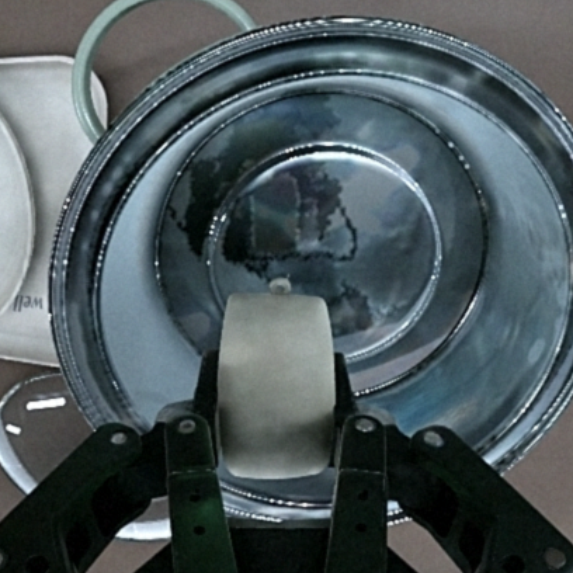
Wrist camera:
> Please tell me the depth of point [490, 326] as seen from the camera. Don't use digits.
Two hundred fifty-seven millimetres.
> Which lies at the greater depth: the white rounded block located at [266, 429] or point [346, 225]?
Point [346, 225].
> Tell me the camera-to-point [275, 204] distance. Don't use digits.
Two hundred forty-four millimetres.
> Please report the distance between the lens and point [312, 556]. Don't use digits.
Eighty-eight millimetres.
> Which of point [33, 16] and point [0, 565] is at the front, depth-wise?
Point [0, 565].
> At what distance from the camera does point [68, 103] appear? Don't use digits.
Two hundred fifty-eight millimetres.
